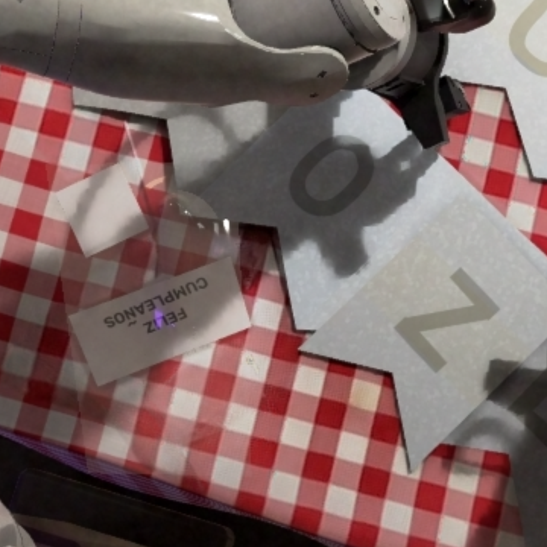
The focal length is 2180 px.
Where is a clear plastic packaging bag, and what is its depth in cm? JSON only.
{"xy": [151, 330], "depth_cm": 152.7}
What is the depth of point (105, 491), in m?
2.176
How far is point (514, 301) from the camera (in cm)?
153.6
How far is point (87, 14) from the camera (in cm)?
122.7
